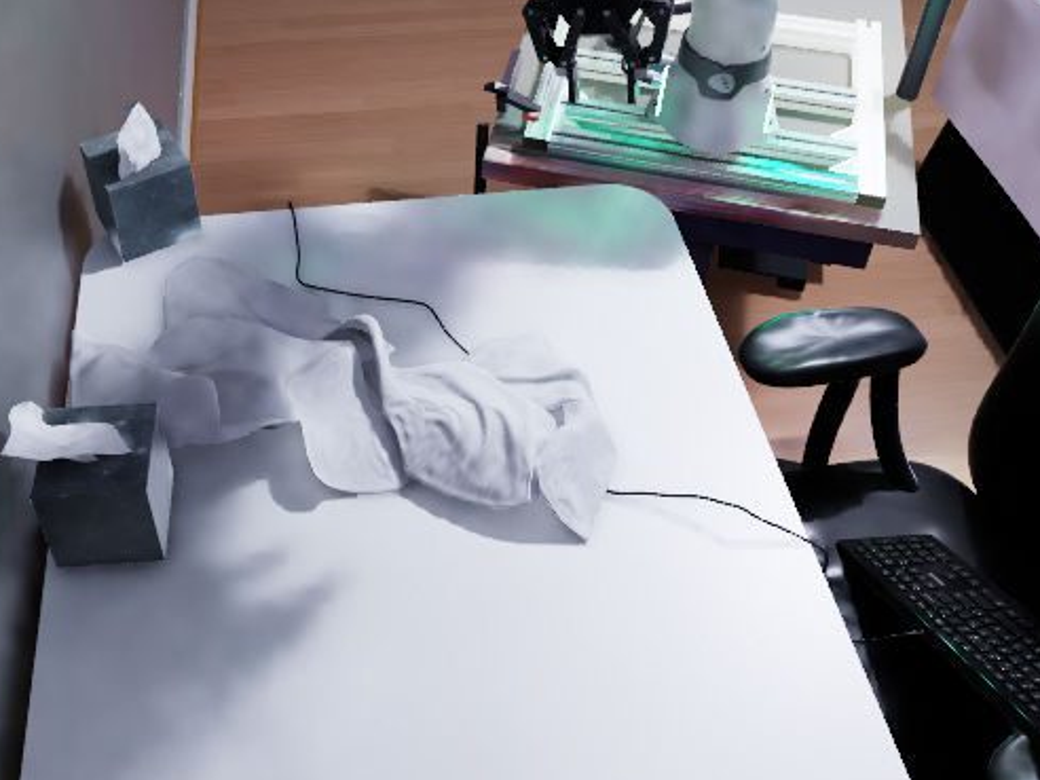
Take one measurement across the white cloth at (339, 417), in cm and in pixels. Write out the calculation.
True span ≈ 20.7 cm
Edge pixels: (324, 486), (364, 315)
Apparent span = sqrt((364 - 324)^2 + (486 - 315)^2) = 176 px
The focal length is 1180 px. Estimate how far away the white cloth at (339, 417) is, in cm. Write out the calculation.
Distance from the camera = focal length * true span / apparent span = 1180 * 20.7 / 176 = 138.8 cm
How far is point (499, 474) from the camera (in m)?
1.248
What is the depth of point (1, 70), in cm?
125.6
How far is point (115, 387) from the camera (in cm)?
130.2
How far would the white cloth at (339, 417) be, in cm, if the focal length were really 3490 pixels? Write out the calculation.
Distance from the camera = focal length * true span / apparent span = 3490 * 20.7 / 176 = 410.5 cm
